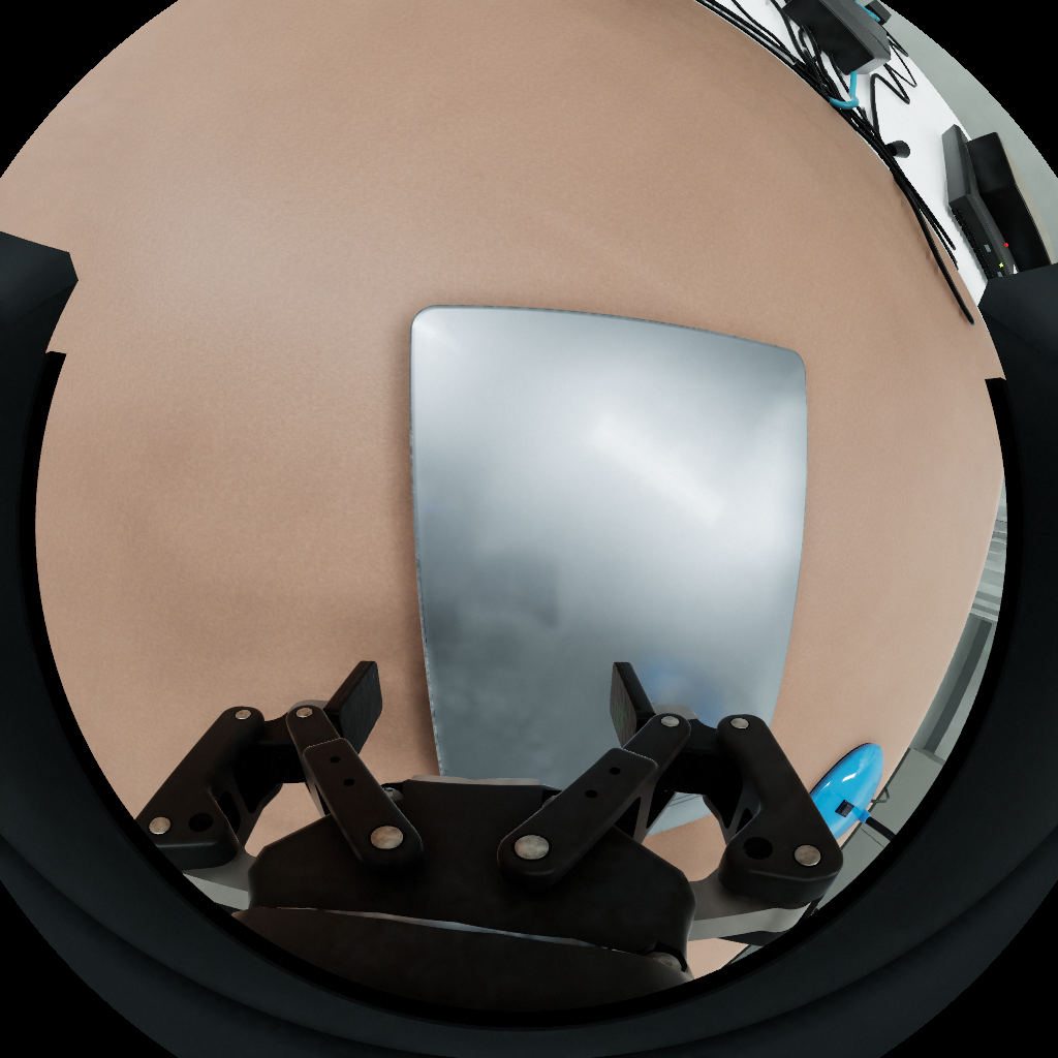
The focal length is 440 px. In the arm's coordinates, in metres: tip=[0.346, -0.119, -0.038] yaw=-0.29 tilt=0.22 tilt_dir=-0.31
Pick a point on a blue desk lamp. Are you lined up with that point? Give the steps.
Blue desk lamp: pixel (851, 798)
Going straight down, the gripper lands at: (487, 650)
Gap right in the image ≈ 0.337 m
Gap up in the image ≈ -0.219 m
Image right, in the arm's axes = (cos(yaw), sin(yaw)) = (cos(-0.29), sin(-0.29)) = (0.958, -0.286)
Image up, in the arm's axes = (-sin(yaw), cos(yaw)) = (0.286, 0.958)
Move = gap right × image right + gap up × image up = 0.337 × (0.958, -0.286) + (-0.219) × (0.286, 0.958) = (0.260, -0.306) m
Target = tip + move = (0.346, -0.119) + (0.260, -0.306) = (0.606, -0.425) m
Length of the move = √(0.260² + (-0.306)²) = 0.402 m
Lined up (within 0.02 m)? 0.402 ≥ 0.02, so no
